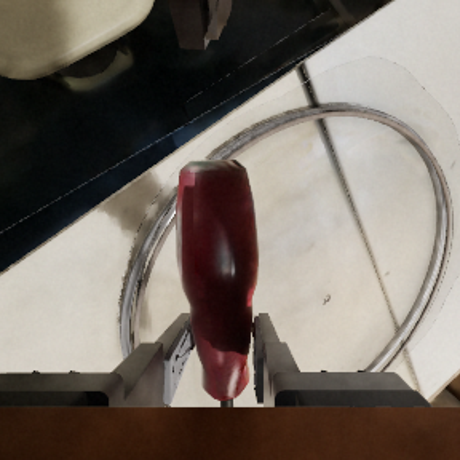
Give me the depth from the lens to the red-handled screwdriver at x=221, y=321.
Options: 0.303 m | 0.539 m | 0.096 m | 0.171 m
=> 0.096 m
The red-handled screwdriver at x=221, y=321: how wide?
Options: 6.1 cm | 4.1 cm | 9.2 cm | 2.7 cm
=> 2.7 cm
